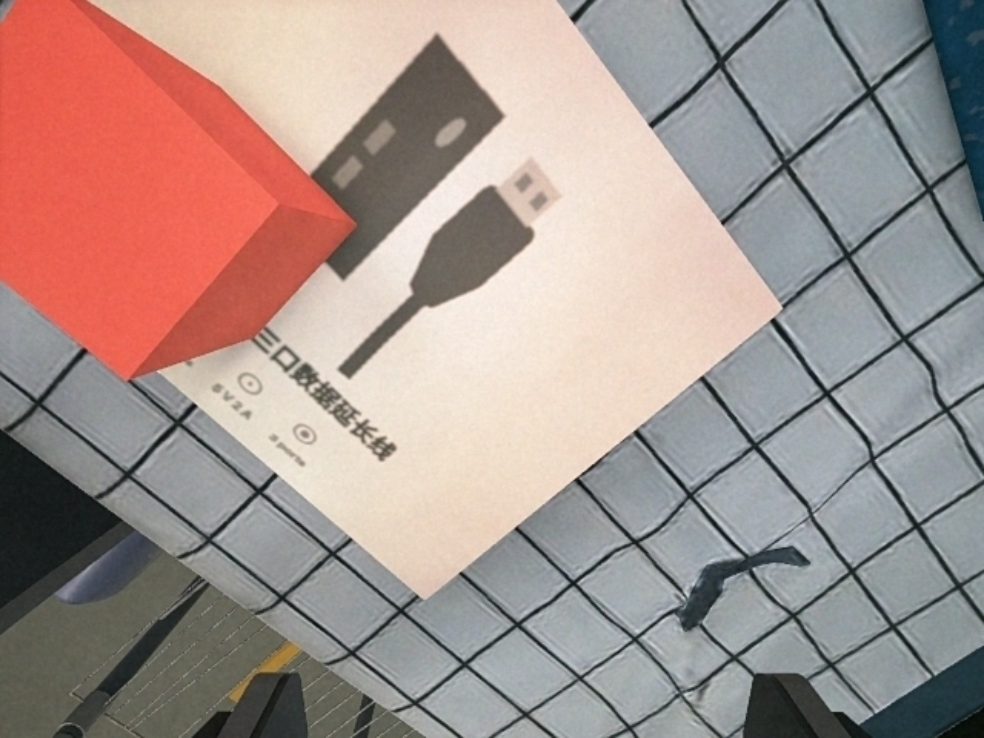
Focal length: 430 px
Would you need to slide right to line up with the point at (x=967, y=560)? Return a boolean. True
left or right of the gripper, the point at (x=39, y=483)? Left
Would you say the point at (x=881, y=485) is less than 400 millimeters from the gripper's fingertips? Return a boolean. True
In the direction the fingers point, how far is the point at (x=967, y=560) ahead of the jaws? About 117 millimeters
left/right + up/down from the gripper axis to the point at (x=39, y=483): Left by 325 millimeters; down by 69 millimeters
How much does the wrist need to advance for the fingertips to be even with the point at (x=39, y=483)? About 203 millimeters
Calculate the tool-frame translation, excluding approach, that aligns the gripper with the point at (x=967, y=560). Right by 235 millimeters; down by 64 millimeters
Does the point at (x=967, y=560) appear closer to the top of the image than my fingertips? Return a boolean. True
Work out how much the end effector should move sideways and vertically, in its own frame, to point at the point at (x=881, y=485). Right by 181 millimeters; down by 22 millimeters
